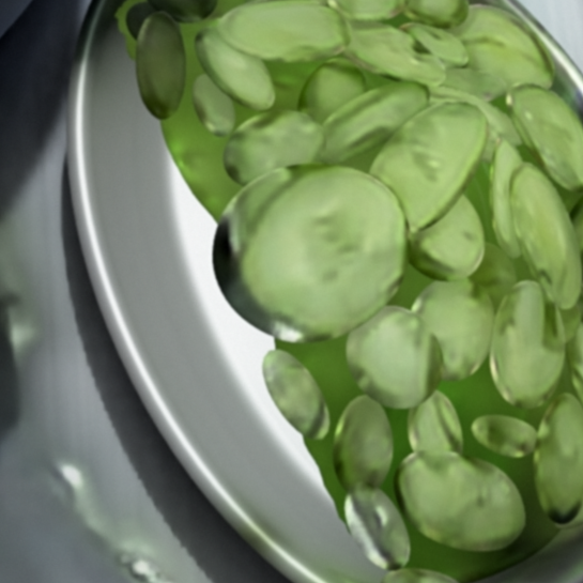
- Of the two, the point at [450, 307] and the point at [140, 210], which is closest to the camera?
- The point at [450, 307]
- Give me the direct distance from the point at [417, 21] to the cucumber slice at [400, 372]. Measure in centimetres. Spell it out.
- Ten centimetres
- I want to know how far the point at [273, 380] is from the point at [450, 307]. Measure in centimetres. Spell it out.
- Four centimetres
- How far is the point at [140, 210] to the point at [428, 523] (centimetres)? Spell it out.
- Twelve centimetres
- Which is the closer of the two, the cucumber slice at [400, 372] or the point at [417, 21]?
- The cucumber slice at [400, 372]
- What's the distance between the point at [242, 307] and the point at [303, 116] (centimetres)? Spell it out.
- Five centimetres
